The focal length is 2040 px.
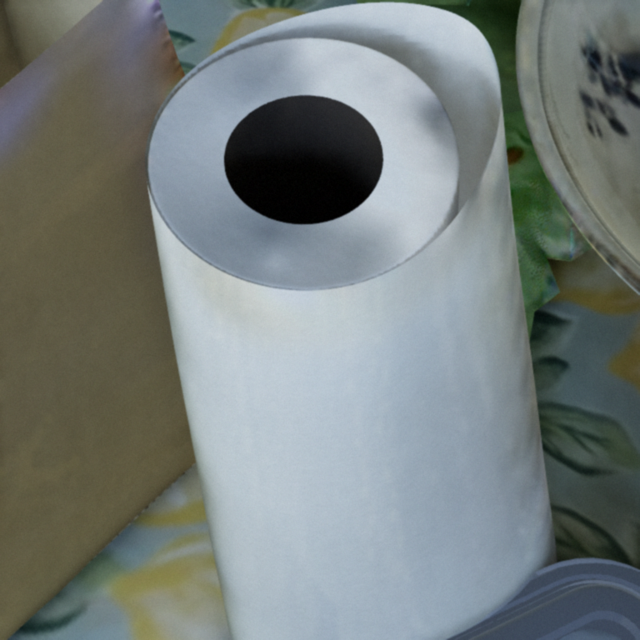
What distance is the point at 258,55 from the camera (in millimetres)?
574

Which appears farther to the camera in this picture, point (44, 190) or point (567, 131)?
point (567, 131)

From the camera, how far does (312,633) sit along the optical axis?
2.324ft

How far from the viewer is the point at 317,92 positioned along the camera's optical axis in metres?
0.568

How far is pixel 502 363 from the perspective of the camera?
630mm

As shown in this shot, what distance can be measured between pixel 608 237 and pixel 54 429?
23.6 centimetres

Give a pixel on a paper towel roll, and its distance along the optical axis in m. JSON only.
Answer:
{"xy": [342, 192], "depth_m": 0.601}

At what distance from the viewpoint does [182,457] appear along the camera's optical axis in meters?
0.803

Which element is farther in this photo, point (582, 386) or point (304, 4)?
point (304, 4)

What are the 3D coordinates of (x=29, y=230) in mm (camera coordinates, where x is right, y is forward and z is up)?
(-86, 607, 27)

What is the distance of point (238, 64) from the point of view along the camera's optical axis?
1.878 ft

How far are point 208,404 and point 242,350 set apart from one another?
4.5 cm

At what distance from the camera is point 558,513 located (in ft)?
2.608

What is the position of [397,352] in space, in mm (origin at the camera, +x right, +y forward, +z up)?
(22, 570, -9)

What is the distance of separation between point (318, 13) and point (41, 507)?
0.233m

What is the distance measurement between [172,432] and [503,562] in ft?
0.462

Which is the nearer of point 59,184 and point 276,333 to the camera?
point 276,333

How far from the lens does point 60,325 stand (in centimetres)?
65.5
